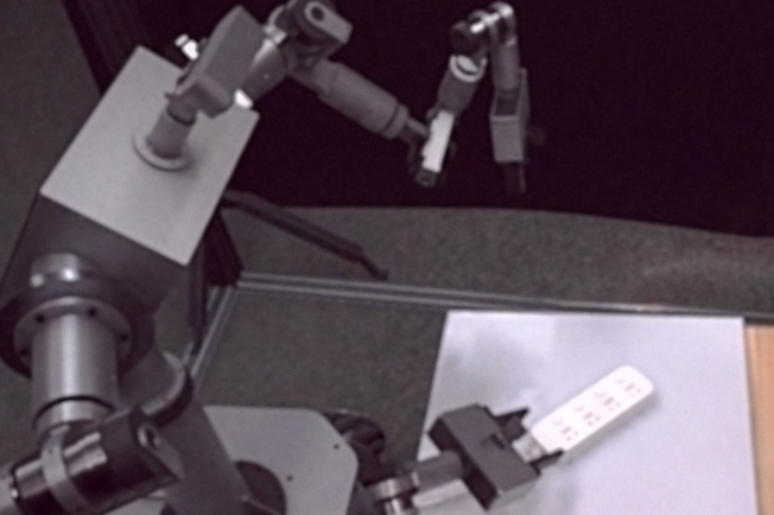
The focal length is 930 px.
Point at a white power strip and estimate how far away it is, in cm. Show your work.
Position in the image: (607, 404)
Edge pixels: (534, 455), (645, 377)
Apparent span = √((645 − 534)² + (455 − 377)²) = 136 px
Actual span ≈ 21.8 cm
Depth = focal length × actual span / apparent span = 930 × 21.8 / 136 = 149.1 cm
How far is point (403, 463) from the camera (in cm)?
220.4
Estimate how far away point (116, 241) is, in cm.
103.4
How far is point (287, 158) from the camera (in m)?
2.822
